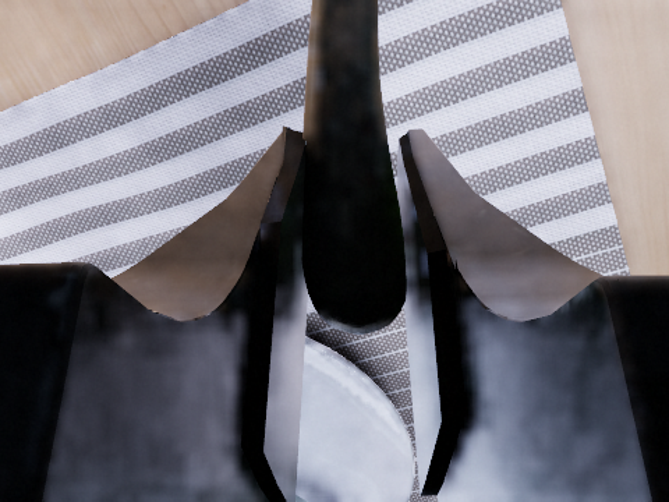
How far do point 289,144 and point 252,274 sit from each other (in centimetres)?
4.5

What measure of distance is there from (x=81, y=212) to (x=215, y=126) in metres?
0.08

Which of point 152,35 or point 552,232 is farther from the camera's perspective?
point 552,232

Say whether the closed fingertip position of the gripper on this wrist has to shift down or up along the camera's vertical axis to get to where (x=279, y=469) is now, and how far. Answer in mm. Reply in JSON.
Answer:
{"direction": "down", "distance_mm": 51}

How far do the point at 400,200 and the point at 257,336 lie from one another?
61 mm

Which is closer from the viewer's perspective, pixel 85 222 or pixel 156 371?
pixel 156 371

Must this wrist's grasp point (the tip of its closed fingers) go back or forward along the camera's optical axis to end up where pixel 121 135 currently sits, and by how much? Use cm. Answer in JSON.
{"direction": "forward", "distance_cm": 20.6}

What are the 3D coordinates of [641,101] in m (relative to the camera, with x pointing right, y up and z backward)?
(0.124, 0.061, -0.321)

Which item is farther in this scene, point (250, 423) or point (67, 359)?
point (250, 423)

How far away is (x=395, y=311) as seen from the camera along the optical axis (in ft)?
0.42

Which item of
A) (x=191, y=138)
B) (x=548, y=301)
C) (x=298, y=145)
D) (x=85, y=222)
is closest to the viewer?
(x=548, y=301)

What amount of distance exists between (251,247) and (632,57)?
263 mm

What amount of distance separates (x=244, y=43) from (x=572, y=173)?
0.486 feet

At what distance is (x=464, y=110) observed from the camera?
0.33 metres

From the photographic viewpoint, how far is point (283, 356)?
10.5 centimetres

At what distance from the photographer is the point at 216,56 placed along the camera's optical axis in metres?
0.33

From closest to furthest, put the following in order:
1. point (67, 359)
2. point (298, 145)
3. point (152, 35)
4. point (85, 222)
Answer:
point (67, 359) < point (298, 145) < point (152, 35) < point (85, 222)

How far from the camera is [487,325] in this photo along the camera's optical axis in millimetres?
69

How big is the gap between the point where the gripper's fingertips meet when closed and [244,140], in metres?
0.21

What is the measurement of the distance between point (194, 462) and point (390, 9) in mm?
271

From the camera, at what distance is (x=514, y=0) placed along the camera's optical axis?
0.988 ft

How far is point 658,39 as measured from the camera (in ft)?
1.01

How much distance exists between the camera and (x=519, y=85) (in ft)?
1.05

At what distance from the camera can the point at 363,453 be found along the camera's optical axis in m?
0.43

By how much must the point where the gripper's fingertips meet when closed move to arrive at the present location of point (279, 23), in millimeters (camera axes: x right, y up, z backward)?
(-25, 68, -171)

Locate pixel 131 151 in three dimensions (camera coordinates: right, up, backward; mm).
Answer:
(-91, 45, -353)

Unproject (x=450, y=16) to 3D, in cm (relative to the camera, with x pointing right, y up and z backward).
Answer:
(4.5, 9.1, -30.7)
